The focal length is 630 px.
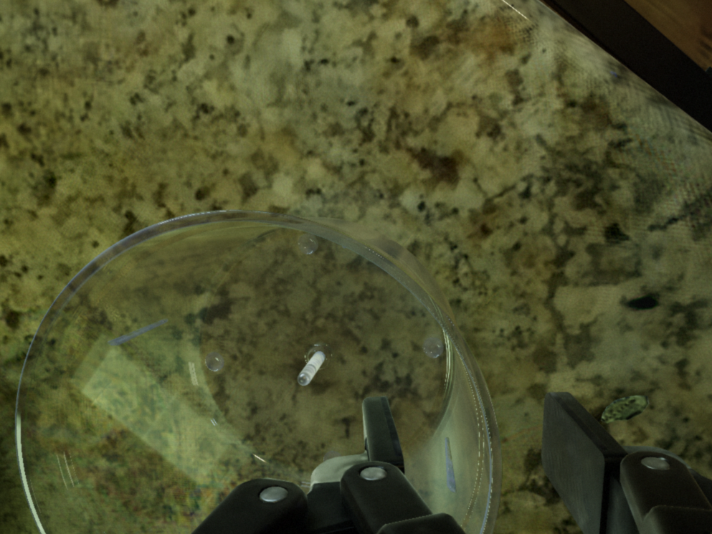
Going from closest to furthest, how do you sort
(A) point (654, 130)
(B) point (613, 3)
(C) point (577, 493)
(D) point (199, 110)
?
(C) point (577, 493) → (A) point (654, 130) → (D) point (199, 110) → (B) point (613, 3)

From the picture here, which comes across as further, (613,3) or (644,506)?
(613,3)

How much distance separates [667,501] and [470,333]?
0.159 metres

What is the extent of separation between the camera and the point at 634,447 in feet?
0.448

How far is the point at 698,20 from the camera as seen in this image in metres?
1.051

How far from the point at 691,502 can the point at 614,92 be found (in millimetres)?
179

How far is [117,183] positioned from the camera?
10.90 inches

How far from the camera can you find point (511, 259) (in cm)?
25.7

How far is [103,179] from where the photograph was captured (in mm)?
277

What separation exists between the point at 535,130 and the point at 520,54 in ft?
0.098

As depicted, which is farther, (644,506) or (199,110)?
(199,110)

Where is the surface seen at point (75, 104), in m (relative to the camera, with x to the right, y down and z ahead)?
(-0.121, -0.070, 0.274)

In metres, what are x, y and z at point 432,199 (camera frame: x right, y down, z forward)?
(0.031, -0.027, 0.258)

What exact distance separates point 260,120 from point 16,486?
0.698 ft

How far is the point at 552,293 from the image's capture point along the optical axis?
0.842ft

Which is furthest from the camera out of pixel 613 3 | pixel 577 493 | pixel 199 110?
pixel 613 3

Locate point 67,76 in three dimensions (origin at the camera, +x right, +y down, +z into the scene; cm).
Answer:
(-12.3, -8.2, 27.3)

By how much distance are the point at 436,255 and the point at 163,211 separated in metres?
0.119

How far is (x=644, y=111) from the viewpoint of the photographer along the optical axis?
9.52 inches

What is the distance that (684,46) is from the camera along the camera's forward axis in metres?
1.060

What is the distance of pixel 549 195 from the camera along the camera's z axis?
251 mm

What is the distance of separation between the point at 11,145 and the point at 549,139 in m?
0.231
